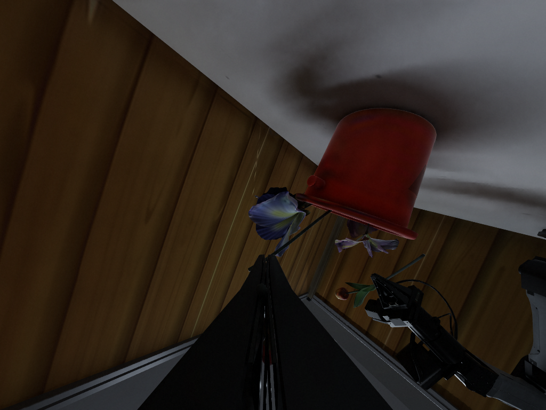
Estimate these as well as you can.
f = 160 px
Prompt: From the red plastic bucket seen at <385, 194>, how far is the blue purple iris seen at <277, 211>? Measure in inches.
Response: ~5.6 inches

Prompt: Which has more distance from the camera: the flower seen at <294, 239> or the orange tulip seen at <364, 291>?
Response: The orange tulip

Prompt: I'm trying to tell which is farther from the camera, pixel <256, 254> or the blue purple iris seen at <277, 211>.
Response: Pixel <256, 254>

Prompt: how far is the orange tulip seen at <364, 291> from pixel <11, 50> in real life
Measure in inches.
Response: ~30.1 inches

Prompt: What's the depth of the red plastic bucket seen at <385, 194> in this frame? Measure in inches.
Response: ~8.3 inches

